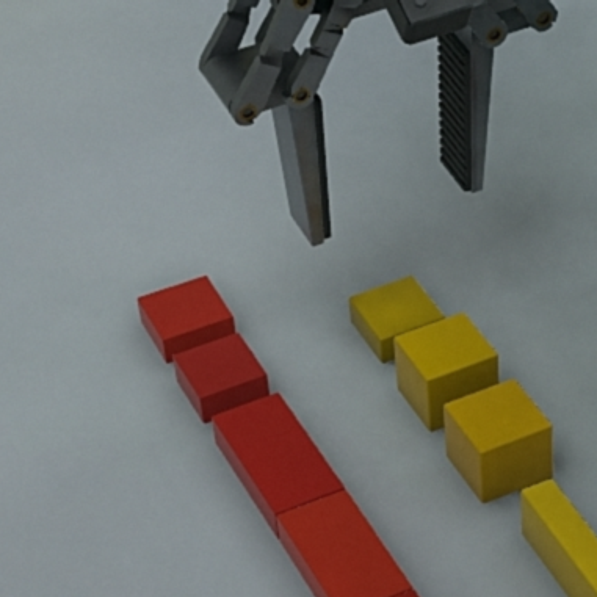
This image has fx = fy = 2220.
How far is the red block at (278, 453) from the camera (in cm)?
82.2
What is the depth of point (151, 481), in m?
0.812
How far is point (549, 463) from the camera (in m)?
0.796
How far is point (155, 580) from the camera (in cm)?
77.6
